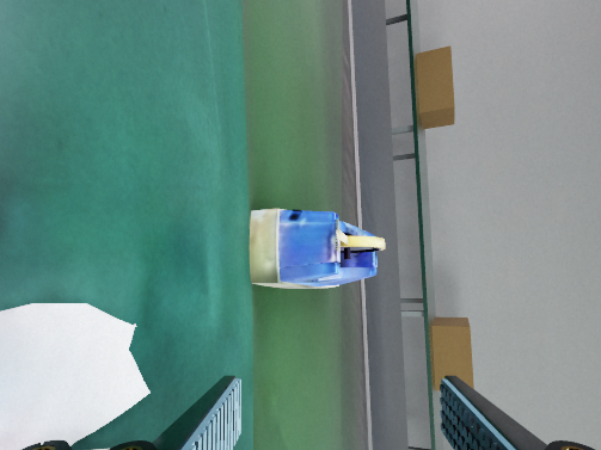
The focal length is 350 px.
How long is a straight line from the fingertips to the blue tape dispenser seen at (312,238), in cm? 19 centimetres.
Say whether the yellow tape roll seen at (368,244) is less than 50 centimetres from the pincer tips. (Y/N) Y.
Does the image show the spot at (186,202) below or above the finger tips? Above.
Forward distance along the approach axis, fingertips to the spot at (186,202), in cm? 11 centimetres.
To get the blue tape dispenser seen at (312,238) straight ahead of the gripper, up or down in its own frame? Up.
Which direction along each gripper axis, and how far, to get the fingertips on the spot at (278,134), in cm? 6 centimetres left, 21 centimetres up and 26 centimetres forward.
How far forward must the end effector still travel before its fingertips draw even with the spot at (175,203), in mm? 96 millimetres.
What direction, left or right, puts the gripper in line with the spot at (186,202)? Left.
